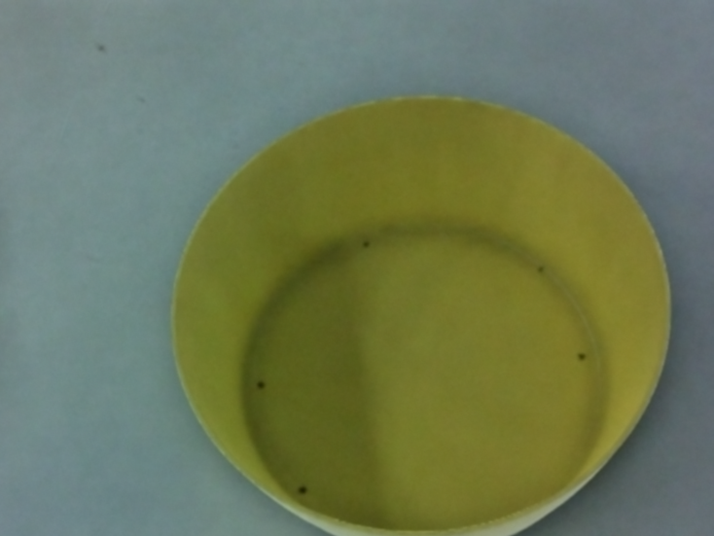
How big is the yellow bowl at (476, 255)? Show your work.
True span ≈ 11.5 cm
Edges: (268, 495), (573, 138)
Span in the image = √((573 - 268)² + (495 - 138)²) = 470 px
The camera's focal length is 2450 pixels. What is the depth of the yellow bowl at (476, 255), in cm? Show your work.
Distance = focal length × true span / span in the image = 2450 × 11.5 / 470 = 59.9 cm
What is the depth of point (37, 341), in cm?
64.1
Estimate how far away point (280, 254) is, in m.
0.630
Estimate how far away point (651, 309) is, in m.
0.586
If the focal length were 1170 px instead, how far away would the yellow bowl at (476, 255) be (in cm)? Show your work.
Distance = focal length × true span / span in the image = 1170 × 11.5 / 470 = 28.6 cm
